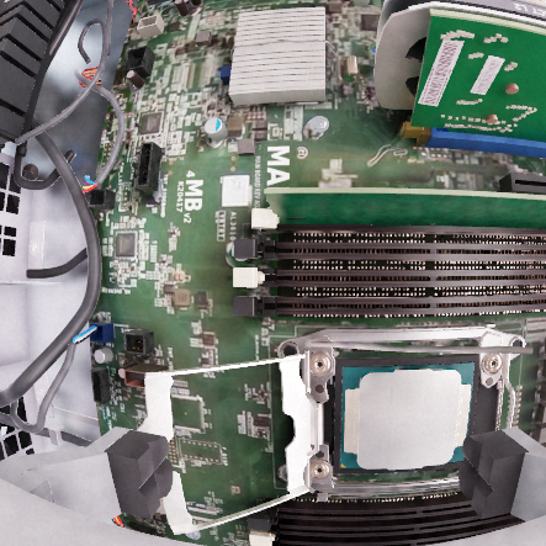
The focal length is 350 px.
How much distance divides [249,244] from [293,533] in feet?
0.426

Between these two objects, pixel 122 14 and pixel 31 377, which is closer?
pixel 31 377

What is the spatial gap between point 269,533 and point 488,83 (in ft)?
0.630

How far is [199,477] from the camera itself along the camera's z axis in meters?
0.145

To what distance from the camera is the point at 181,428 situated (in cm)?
14.7

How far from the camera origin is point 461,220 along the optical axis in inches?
4.57

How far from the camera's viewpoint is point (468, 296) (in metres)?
0.121

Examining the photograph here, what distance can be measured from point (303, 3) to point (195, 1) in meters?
0.060

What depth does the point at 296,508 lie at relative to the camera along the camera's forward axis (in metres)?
0.130

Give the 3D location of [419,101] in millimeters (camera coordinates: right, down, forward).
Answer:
(48, -58, 101)

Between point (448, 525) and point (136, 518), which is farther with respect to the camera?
point (136, 518)

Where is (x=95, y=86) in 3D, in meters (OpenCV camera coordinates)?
(-0.087, -0.085, 0.136)

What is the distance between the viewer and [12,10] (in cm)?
10.2

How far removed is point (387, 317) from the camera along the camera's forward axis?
132 millimetres

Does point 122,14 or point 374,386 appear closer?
point 374,386

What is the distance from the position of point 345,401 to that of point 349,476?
0.131 feet

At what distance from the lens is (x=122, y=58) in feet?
0.521
